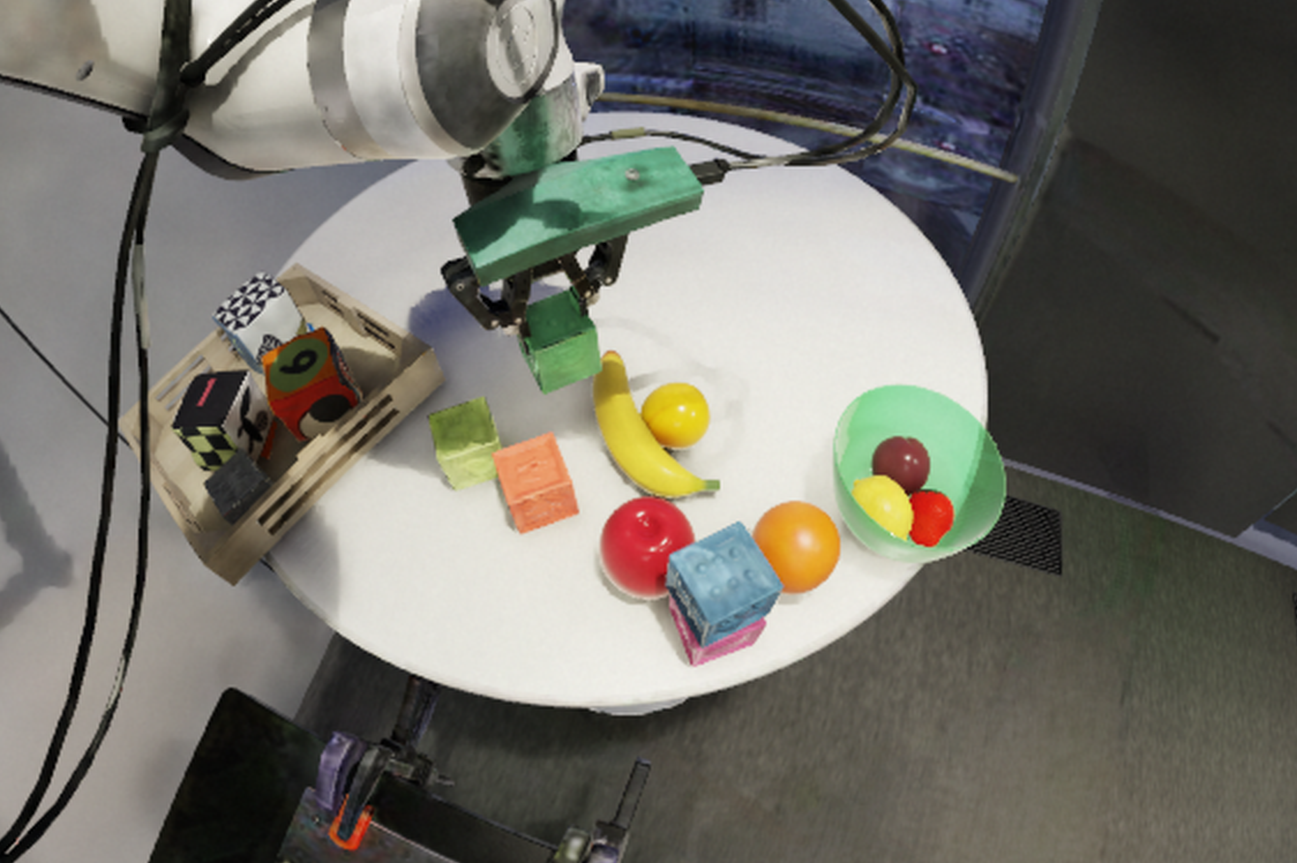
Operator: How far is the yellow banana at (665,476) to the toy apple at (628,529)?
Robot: 8.2cm
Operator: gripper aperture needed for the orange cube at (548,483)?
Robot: 5.2cm
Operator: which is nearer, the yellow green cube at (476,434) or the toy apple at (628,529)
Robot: the toy apple
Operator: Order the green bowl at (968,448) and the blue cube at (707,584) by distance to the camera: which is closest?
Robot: the blue cube
